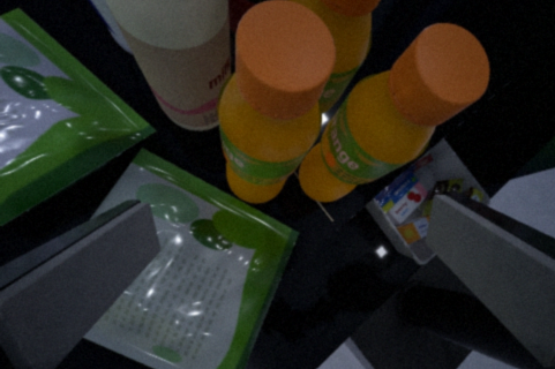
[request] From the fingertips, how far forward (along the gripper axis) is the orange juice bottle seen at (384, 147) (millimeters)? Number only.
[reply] 48
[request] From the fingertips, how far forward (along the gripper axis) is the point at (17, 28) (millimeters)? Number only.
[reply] 144
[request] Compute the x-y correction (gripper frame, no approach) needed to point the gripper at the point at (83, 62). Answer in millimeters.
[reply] 169 to the left, 67 up
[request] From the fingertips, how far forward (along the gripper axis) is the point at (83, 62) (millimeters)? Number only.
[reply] 172
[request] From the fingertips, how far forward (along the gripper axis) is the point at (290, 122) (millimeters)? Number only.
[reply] 31
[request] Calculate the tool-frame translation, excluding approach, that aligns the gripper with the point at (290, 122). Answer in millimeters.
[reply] 1 to the left, 29 up
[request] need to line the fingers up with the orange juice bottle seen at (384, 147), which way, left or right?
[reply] right
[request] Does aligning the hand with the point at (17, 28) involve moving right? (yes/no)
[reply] no
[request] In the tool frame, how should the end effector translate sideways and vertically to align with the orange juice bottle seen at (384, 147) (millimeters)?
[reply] 43 to the right, 18 up
